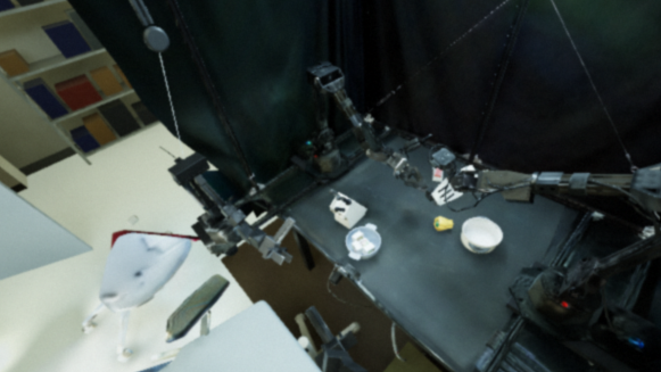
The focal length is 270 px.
- Could you estimate how far the white toy cooking pot seen at <473, 234> is from the camera, in mm? Just the number.
= 943
- Edge to edge, how wide is the white toy cooking pot seen at <473, 234>, in mm? Just the number.
= 120
